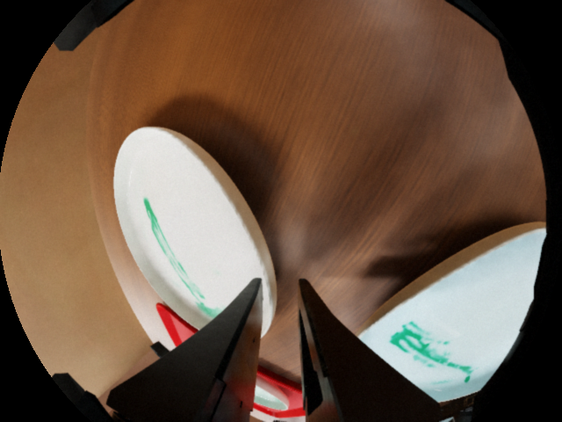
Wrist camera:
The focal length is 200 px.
Which one is closer to the lens, the surface at (344, 117) or the surface at (266, 232), in this image?
The surface at (344, 117).
How much distance separates the camera from the surface at (212, 55)? Answer in cm.
8 cm.
Check whether the surface at (125, 224) lies at a greater depth than the surface at (291, 131). Reply YES or NO.
YES.
In three-dimensional space, how far apart are the surface at (390, 321) and the surface at (266, 232)? Answer in cm.
9 cm.
how far away is the surface at (390, 321) from the camera in this shot
Answer in cm.
9 cm.
